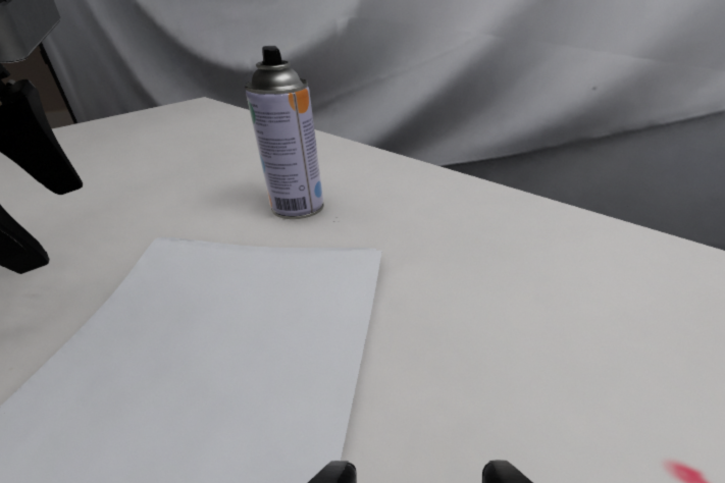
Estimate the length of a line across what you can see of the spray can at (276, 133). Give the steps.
Actual size ≈ 5.8 cm
Edges: (256, 138), (313, 125)
Apparent size = √((313 - 256)² + (138 - 125)²) = 58 px
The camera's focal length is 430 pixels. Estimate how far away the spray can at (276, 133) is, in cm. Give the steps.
Depth = focal length × actual size / apparent size = 430 × 5.8 / 58 = 43.0 cm
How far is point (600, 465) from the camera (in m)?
0.242
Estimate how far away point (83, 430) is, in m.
0.253
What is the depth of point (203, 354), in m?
0.303
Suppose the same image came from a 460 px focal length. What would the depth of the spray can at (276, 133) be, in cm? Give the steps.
Depth = focal length × actual size / apparent size = 460 × 5.8 / 58 = 46.0 cm
